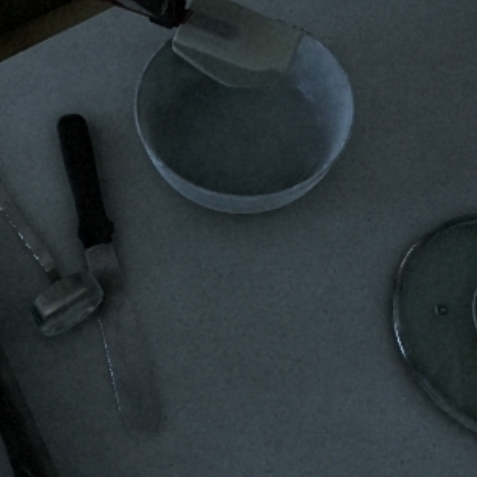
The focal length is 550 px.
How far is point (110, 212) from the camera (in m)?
0.486
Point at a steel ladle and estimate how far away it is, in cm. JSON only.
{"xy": [80, 294], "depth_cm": 40.4}
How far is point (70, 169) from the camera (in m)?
0.487
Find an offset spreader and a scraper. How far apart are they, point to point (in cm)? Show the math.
Offset spreader: pixel (125, 360), depth ≈ 43.0 cm
Scraper: pixel (230, 31), depth ≈ 43.0 cm
Offset across the image ≈ 27.1 cm
Depth offset = 43.0 - 43.0 = 0.0 cm
Total distance = √(offset across the image² + depth offset²) = √(27.1² + 0.0²) = 27.1 cm
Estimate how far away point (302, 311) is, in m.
0.440
